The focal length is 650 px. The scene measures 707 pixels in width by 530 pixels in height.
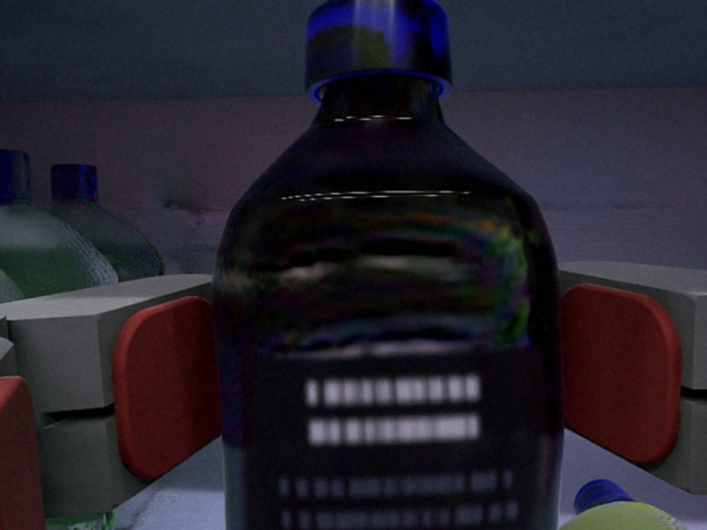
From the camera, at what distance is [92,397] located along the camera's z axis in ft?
0.354

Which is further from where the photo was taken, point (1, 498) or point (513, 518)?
point (513, 518)

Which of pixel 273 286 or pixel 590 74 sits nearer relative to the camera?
pixel 273 286

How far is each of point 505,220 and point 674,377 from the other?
0.039m

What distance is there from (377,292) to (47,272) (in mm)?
270

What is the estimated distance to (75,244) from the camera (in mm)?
347

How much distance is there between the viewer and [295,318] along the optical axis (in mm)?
120

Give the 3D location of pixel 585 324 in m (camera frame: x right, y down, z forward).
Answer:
(0.045, 0.012, 0.127)

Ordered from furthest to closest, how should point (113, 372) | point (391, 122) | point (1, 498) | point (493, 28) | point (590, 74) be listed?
point (590, 74) → point (493, 28) → point (391, 122) → point (113, 372) → point (1, 498)

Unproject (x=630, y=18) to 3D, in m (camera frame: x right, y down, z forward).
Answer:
(0.150, -0.134, 0.354)

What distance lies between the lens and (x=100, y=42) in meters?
0.405

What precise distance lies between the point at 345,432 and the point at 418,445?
0.013 m

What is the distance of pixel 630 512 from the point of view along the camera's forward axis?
0.310 metres

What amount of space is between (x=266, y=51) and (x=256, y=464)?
13.91 inches

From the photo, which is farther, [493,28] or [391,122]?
[493,28]

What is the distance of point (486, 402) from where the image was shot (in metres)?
0.120

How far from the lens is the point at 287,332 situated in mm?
120

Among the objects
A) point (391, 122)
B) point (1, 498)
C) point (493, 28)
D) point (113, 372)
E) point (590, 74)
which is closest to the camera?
point (1, 498)

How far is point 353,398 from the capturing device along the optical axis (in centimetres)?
11.8

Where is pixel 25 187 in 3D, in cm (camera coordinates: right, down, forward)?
(-17.7, -4.2, 35.2)

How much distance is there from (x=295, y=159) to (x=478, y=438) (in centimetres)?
6.4

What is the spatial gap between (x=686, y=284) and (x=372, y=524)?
7.1 cm

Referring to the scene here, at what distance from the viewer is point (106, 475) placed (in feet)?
0.360
